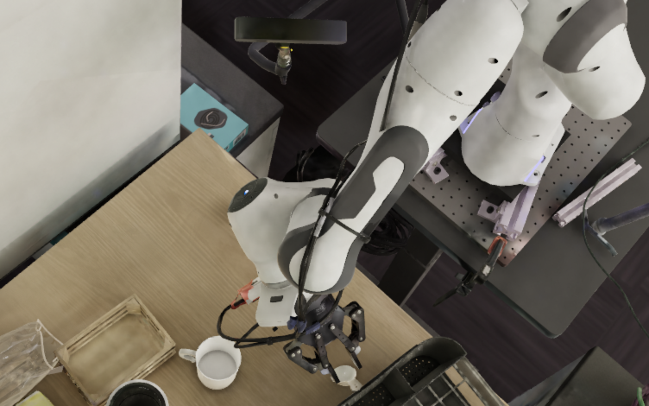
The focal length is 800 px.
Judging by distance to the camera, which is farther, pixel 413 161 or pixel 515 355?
pixel 515 355

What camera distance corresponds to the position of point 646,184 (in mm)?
1670

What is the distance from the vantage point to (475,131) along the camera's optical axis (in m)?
1.505

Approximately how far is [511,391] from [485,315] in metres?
0.220

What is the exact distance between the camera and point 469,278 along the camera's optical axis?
1.541m

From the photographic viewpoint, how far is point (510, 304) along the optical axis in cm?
152.5

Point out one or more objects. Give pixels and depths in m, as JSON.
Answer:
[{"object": "wooden crate", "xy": [116, 353], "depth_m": 1.305}, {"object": "cutlery holder", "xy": [444, 350], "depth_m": 1.288}, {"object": "white cup", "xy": [217, 357], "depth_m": 1.322}]

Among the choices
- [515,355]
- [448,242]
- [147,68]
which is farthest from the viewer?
[515,355]

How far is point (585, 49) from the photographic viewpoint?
908 mm

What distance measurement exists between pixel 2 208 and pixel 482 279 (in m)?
0.851

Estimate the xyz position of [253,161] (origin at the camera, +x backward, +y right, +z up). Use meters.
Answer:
(-1.924, -0.172, 0.099)

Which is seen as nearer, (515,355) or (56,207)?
(56,207)

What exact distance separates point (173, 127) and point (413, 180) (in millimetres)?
493

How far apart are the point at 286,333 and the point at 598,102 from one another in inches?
24.47

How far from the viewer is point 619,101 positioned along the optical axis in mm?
1201

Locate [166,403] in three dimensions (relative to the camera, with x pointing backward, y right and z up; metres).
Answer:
(-1.132, -0.227, -0.289)

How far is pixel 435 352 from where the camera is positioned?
131.1cm

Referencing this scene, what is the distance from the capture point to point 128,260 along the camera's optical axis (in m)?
1.385
